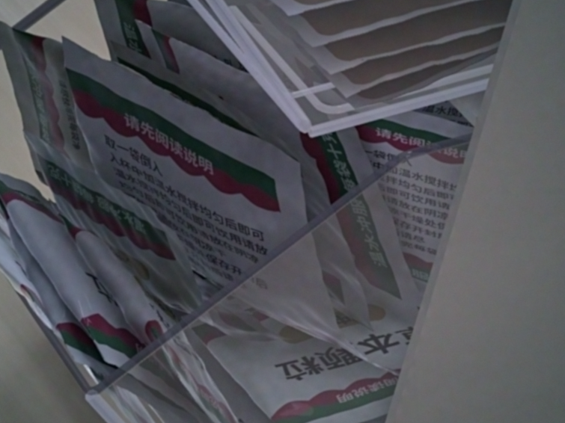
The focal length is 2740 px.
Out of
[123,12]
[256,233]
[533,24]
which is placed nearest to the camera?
[533,24]

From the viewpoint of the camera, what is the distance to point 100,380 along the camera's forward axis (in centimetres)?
64.0

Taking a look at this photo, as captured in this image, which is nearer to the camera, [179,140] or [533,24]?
[533,24]

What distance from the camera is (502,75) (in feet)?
1.985

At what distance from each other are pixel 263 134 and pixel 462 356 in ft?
0.236

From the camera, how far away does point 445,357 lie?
647mm

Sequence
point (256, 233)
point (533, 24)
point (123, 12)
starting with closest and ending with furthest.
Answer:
point (533, 24) < point (256, 233) < point (123, 12)

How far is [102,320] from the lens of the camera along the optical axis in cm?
62.4

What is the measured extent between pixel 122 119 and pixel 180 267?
0.128 feet

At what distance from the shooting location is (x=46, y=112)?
695mm

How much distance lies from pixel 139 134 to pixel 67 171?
0.066 ft

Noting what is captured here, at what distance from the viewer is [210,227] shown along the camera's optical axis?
2.129 ft

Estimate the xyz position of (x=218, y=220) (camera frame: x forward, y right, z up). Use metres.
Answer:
(0.644, -0.015, -0.002)

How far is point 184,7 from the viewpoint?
683 millimetres

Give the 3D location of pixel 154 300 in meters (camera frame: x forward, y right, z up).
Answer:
(0.655, -0.031, -0.021)

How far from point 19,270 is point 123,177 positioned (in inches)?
1.67

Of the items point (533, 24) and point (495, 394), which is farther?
point (495, 394)

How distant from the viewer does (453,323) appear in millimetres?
642

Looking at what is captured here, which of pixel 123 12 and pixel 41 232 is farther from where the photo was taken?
pixel 123 12

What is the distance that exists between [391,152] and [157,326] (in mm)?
81

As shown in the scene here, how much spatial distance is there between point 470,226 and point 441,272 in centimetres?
1.3

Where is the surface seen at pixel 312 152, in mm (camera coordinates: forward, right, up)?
(668, 7, 14)

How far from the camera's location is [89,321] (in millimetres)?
621
